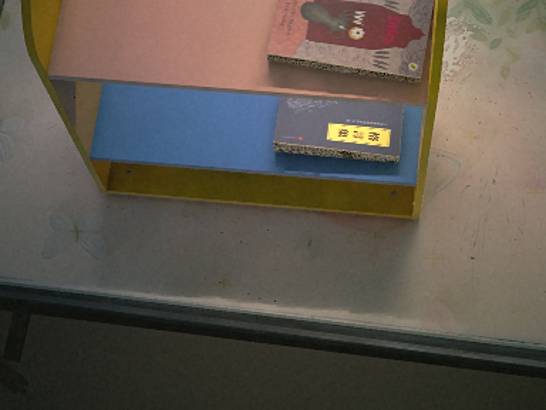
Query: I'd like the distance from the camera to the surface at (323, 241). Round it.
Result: I'd say 6 feet.
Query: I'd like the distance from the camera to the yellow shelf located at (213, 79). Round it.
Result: I'd say 5 feet.
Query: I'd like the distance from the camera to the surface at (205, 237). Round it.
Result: I'd say 6 feet.
